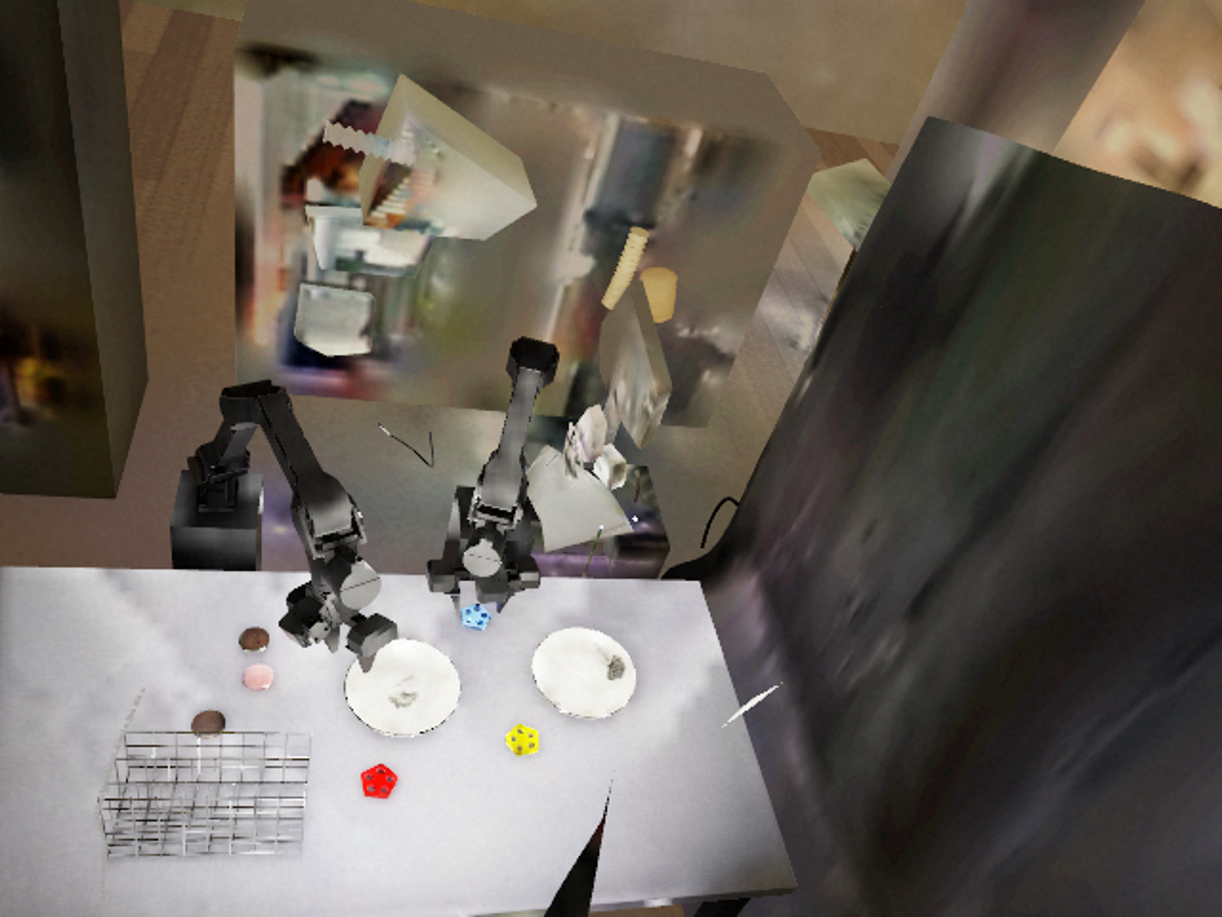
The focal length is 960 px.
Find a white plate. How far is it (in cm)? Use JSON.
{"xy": [581, 690], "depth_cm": 160.7}
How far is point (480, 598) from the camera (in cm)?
153.8
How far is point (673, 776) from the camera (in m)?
1.54
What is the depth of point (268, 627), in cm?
155.2
